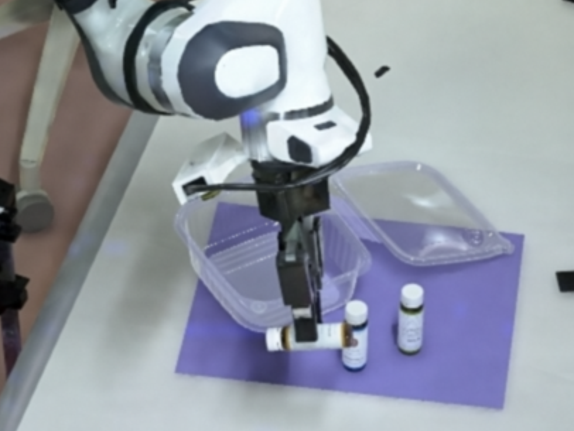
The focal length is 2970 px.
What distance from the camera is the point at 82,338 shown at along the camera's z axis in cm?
298.7

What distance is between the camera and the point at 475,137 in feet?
10.585

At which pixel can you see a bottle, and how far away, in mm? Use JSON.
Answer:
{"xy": [409, 335], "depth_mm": 2949}

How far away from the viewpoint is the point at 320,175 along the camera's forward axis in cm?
265.2

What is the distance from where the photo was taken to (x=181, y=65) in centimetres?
261.1

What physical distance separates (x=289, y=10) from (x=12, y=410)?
1.725 feet

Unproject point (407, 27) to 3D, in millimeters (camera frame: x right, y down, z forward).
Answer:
(137, -213, 3370)

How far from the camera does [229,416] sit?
2907mm

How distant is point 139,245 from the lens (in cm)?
309.1

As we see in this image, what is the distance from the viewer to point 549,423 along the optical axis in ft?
9.527

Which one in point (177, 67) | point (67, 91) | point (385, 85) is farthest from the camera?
point (67, 91)

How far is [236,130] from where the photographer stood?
3.231 metres

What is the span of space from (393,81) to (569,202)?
0.271 m

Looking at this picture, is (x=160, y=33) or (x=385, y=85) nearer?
(x=160, y=33)

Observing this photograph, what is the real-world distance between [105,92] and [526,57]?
29.57 inches

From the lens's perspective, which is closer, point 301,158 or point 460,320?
point 301,158

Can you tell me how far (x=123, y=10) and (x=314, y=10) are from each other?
6.82 inches

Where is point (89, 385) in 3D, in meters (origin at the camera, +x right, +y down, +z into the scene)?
(-0.195, 0.168, 2.937)
